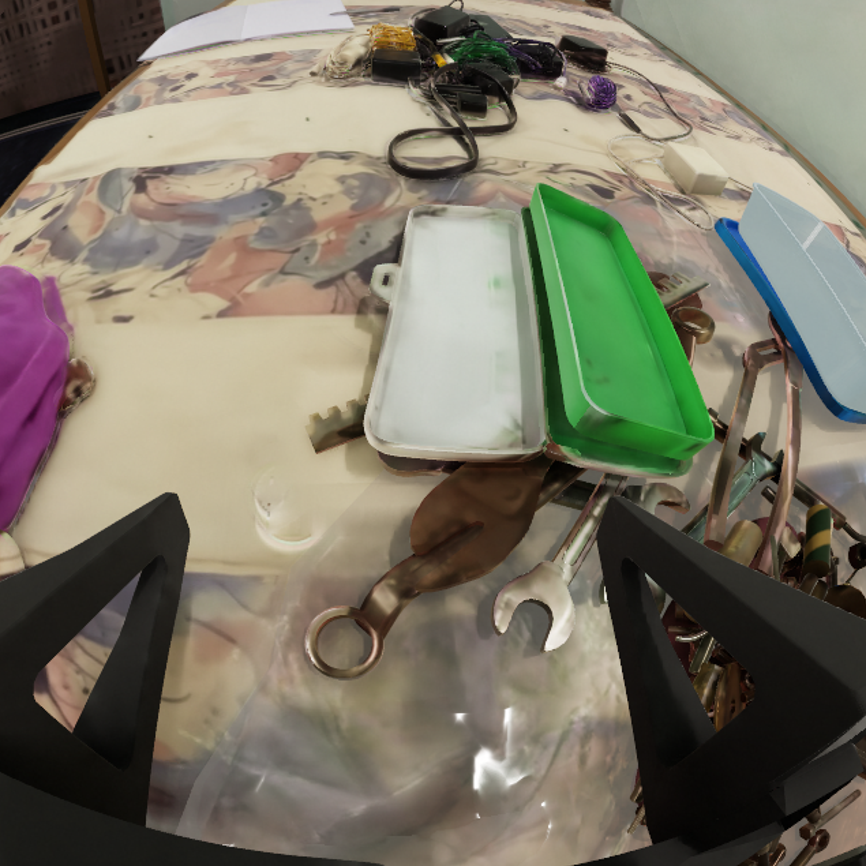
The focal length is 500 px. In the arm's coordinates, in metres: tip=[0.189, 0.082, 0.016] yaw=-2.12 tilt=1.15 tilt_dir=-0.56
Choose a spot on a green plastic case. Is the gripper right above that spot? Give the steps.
Green plastic case: at (603, 312)
Spot straight below the gripper: (391, 593)
Gap right in the image ≈ 0.110 m
Gap up in the image ≈ 0.134 m
Image right, in the arm's axes = (cos(yaw), sin(yaw)) = (cos(-2.12), sin(-2.12)) = (-0.522, -0.853)
Image up, in the arm's axes = (-sin(yaw), cos(yaw)) = (0.853, -0.522)
Move = gap right × image right + gap up × image up = 0.110 × (-0.522, -0.853) + 0.134 × (0.853, -0.522) = (0.057, -0.164) m
Target = tip + move = (0.189, 0.082) + (0.057, -0.164) = (0.246, -0.082) m
Distance to move = √(0.057² + (-0.164)²) = 0.174 m
Lined up (within 0.02 m)? 0.174 ≥ 0.02, so no
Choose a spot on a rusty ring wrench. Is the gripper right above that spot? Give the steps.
Rusty ring wrench: at (374, 610)
Spot straight below the gripper: (391, 593)
Gap right in the image ≈ -0.006 m
Gap up in the image ≈ -0.005 m
Image right, in the arm's axes = (cos(yaw), sin(yaw)) = (cos(-2.12), sin(-2.12)) = (-0.522, -0.853)
Image up, in the arm's axes = (-sin(yaw), cos(yaw)) = (0.853, -0.522)
Move = gap right × image right + gap up × image up = -0.006 × (-0.522, -0.853) + (-0.005) × (0.853, -0.522) = (-0.001, 0.008) m
Target = tip + move = (0.189, 0.082) + (-0.001, 0.008) = (0.188, 0.090) m
Distance to move = √((-0.001)² + 0.008²) = 0.008 m
Lined up (within 0.02 m)? 0.008 < 0.02, so yes
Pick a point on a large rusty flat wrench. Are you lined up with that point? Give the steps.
Large rusty flat wrench: at (506, 499)
Spot straight below the gripper: (391, 593)
Gap right in the image ≈ 0.047 m
Gap up in the image ≈ 0.037 m
Image right, in the arm's axes = (cos(yaw), sin(yaw)) = (cos(-2.12), sin(-2.12)) = (-0.522, -0.853)
Image up, in the arm's axes = (-sin(yaw), cos(yaw)) = (0.853, -0.522)
Move = gap right × image right + gap up × image up = 0.047 × (-0.522, -0.853) + 0.037 × (0.853, -0.522) = (0.007, -0.059) m
Target = tip + move = (0.189, 0.082) + (0.007, -0.059) = (0.196, 0.023) m
Distance to move = √(0.007² + (-0.059)²) = 0.059 m
Lined up (within 0.02 m)? 0.059 ≥ 0.02, so no
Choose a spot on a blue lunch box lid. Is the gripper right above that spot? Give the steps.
Blue lunch box lid: at (737, 247)
Spot straight below the gripper: (391, 593)
Gap right in the image ≈ 0.268 m
Gap up in the image ≈ 0.233 m
Image right, in the arm's axes = (cos(yaw), sin(yaw)) = (cos(-2.12), sin(-2.12)) = (-0.522, -0.853)
Image up, in the arm's axes = (-sin(yaw), cos(yaw)) = (0.853, -0.522)
Move = gap right × image right + gap up × image up = 0.268 × (-0.522, -0.853) + 0.233 × (0.853, -0.522) = (0.059, -0.350) m
Target = tip + move = (0.189, 0.082) + (0.059, -0.350) = (0.248, -0.268) m
Distance to move = √(0.059² + (-0.350)²) = 0.355 m
Lined up (within 0.02 m)? 0.355 ≥ 0.02, so no
